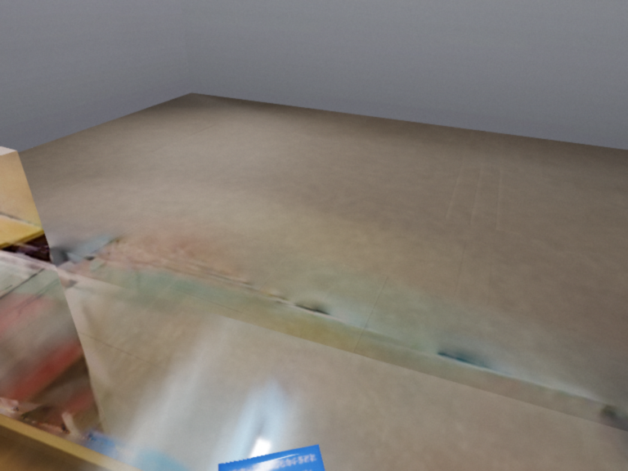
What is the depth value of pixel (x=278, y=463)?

Roughly 0.196 meters

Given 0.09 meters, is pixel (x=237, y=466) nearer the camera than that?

No

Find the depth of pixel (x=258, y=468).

Roughly 0.193 meters

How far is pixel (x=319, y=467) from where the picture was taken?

Roughly 0.195 meters

